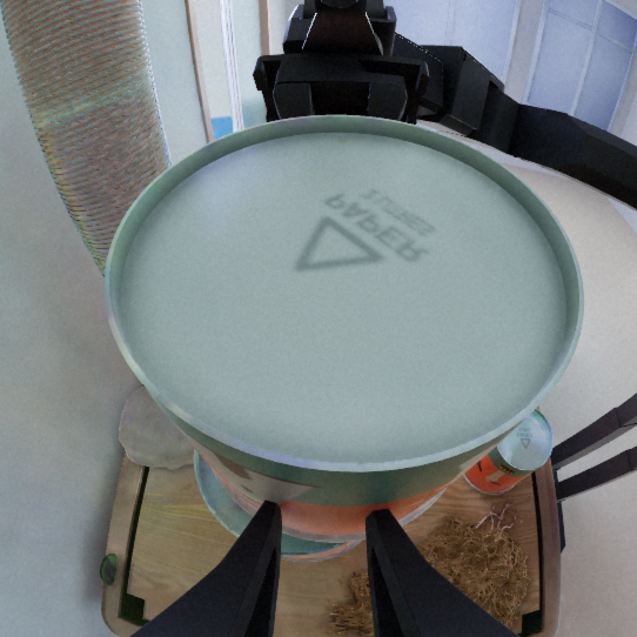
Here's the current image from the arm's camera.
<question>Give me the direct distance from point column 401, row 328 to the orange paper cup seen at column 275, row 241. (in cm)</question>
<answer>3.9 centimeters.</answer>
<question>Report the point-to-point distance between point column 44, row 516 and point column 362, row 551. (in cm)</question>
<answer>57.6 centimeters.</answer>
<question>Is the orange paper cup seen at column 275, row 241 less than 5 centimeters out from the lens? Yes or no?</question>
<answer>No.</answer>
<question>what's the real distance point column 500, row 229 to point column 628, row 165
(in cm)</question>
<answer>42.0 centimeters.</answer>
